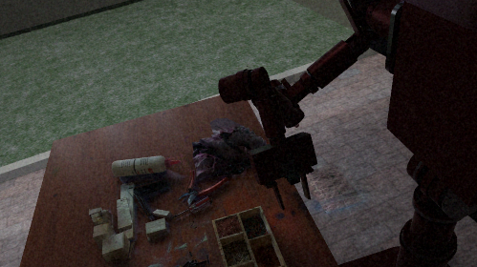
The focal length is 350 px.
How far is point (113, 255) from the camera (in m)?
1.000
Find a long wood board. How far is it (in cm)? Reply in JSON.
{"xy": [127, 190], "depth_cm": 120.2}
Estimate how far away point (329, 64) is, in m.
0.963
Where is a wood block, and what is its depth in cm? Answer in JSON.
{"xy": [117, 252], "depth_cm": 100.0}
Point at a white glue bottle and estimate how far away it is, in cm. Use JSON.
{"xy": [145, 167], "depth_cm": 123.1}
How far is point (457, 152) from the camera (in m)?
0.651
